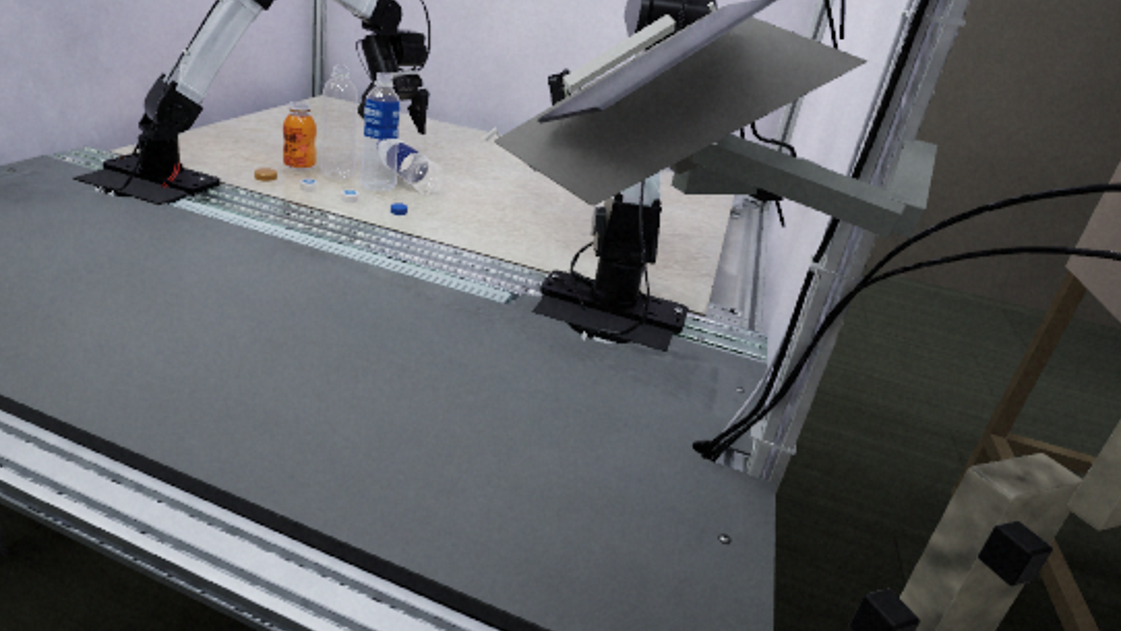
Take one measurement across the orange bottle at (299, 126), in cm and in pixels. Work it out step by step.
Physical span ≈ 12.5 cm
Edges: (299, 101), (299, 169)
Apparent span = 169 - 101 = 68 px
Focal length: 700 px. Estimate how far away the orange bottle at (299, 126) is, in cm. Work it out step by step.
Depth = focal length × physical span / apparent span = 700 × 12.5 / 68 = 128.7 cm
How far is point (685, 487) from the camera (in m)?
0.66
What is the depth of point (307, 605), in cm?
50.6
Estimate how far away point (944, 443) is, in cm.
209.2
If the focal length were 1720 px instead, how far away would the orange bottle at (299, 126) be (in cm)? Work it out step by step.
Depth = focal length × physical span / apparent span = 1720 × 12.5 / 68 = 316.2 cm
